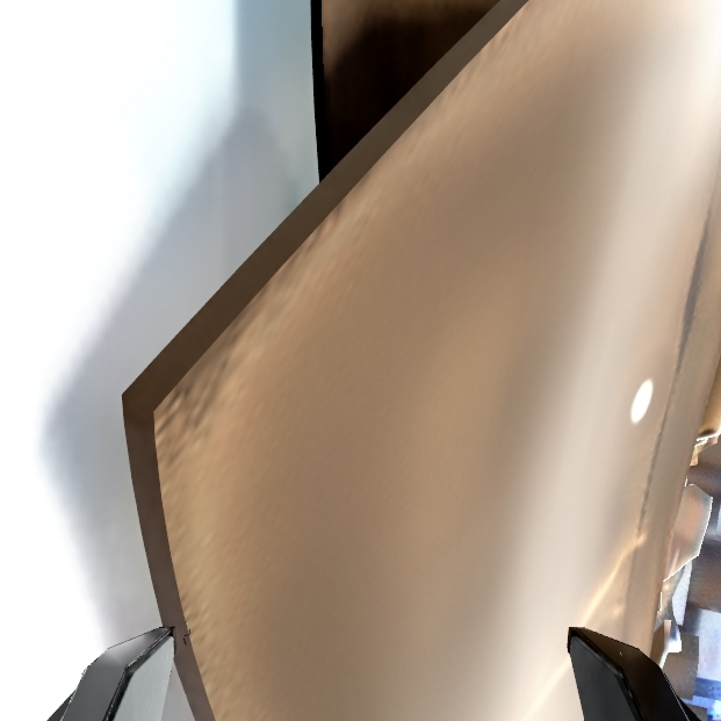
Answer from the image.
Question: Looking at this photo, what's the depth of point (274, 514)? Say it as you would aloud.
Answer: Eight inches.

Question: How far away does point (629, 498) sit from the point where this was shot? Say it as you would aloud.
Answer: Seventeen inches.

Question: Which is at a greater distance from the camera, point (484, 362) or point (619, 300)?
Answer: Point (619, 300).

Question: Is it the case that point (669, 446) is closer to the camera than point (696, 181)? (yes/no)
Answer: No.

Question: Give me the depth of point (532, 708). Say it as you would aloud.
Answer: Fifteen inches.

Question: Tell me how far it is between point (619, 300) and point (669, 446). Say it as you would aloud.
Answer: Five inches.

